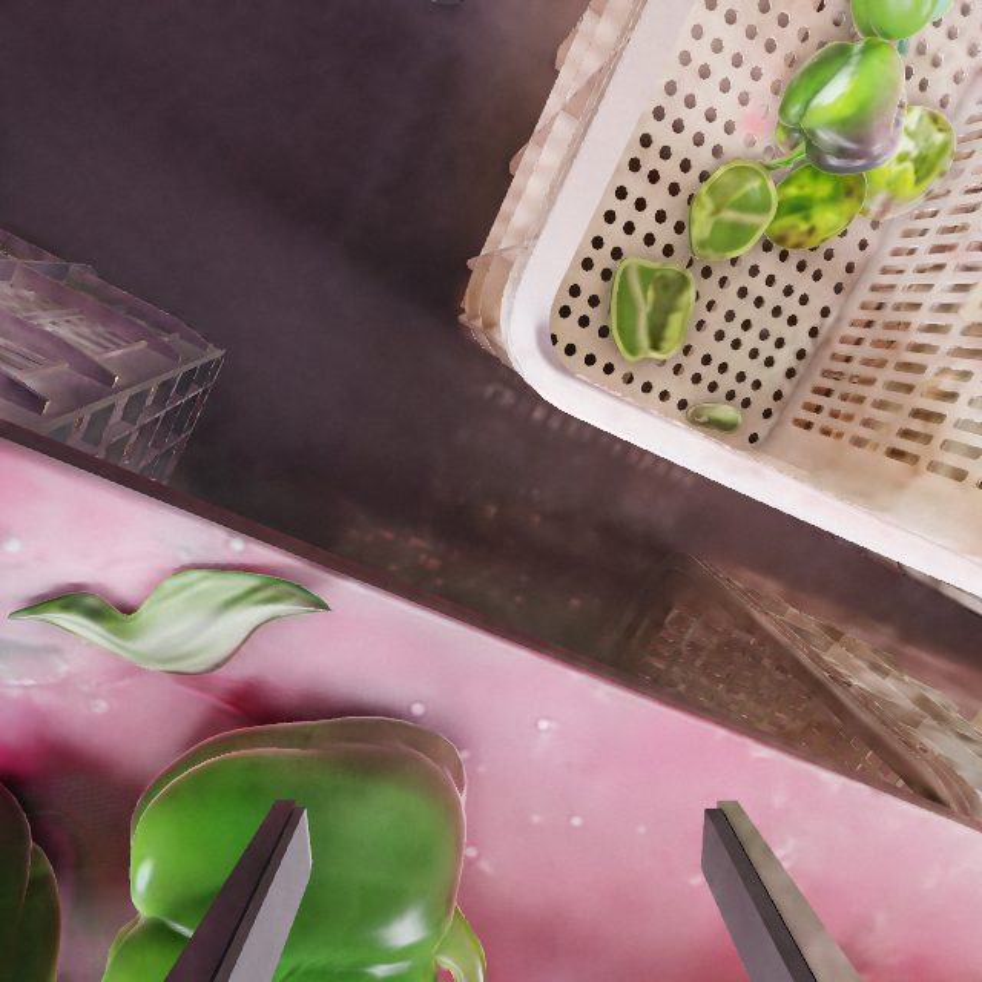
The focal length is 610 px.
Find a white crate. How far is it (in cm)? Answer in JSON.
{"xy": [537, 218], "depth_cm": 26.7}
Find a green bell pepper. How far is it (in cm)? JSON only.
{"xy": [847, 128], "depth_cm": 44.8}
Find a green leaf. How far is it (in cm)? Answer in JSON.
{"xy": [201, 611], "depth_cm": 18.3}
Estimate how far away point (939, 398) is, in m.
0.442
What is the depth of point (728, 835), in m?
0.115
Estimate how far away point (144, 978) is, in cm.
13.6
